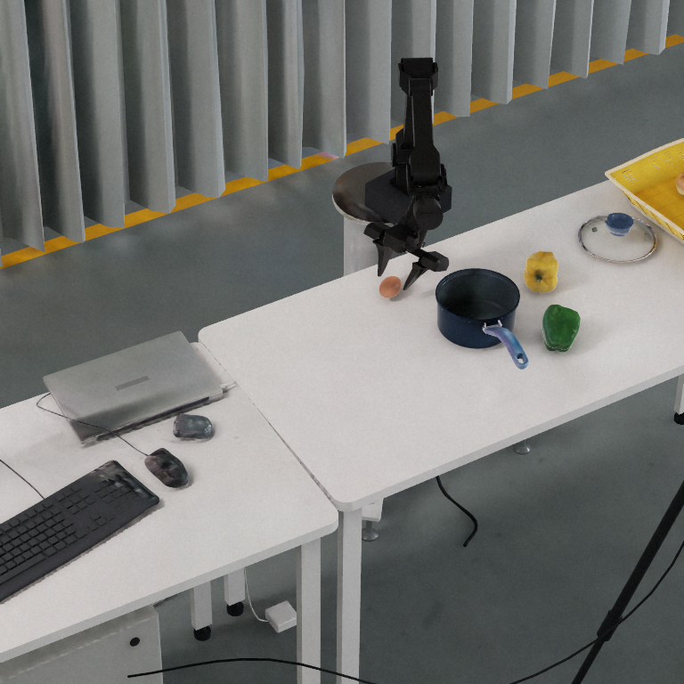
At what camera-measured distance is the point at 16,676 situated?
4.22 meters

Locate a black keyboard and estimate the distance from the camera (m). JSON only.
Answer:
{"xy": [101, 490], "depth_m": 4.028}

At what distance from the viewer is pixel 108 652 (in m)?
4.33

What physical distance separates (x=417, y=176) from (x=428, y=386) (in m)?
0.44

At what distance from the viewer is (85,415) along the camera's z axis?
4.19 metres

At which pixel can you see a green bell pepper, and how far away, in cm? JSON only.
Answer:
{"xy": [560, 331], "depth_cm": 435.2}

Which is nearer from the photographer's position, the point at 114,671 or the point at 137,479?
the point at 137,479

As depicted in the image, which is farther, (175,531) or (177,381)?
(177,381)

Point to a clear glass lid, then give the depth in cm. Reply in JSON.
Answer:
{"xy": [638, 240], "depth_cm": 462.9}

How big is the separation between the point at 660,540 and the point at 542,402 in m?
0.37

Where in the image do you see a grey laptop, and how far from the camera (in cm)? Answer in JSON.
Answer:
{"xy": [175, 378], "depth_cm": 427.7}

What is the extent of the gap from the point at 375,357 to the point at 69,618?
0.91 meters

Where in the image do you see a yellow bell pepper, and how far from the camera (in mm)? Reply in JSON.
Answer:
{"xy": [534, 278], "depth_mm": 4502}

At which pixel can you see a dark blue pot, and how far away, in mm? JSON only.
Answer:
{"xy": [478, 298], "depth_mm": 4488}

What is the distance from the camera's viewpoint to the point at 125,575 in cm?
388.4

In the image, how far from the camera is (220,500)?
13.237 ft

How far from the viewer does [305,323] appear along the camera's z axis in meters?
4.44

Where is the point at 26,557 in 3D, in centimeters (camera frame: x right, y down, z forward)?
(-57.7, 39.4, 389.1)

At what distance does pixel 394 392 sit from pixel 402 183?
70.5 cm

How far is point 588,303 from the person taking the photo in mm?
4498

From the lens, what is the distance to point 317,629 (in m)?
4.22

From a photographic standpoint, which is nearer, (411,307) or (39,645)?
(39,645)

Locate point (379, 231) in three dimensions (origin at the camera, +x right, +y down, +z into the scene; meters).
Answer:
(0.079, -0.233, 4.469)
